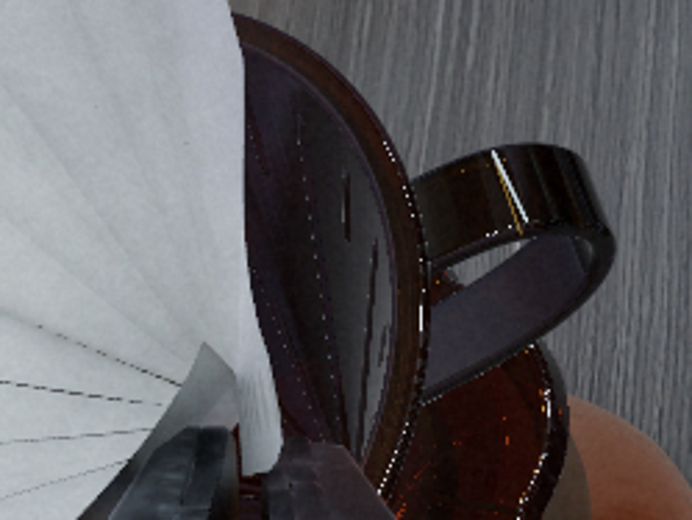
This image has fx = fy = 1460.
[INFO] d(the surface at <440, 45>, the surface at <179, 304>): 23.4 centimetres.
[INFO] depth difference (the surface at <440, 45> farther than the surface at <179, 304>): 21.6 centimetres.
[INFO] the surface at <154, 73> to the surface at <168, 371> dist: 6.9 centimetres.
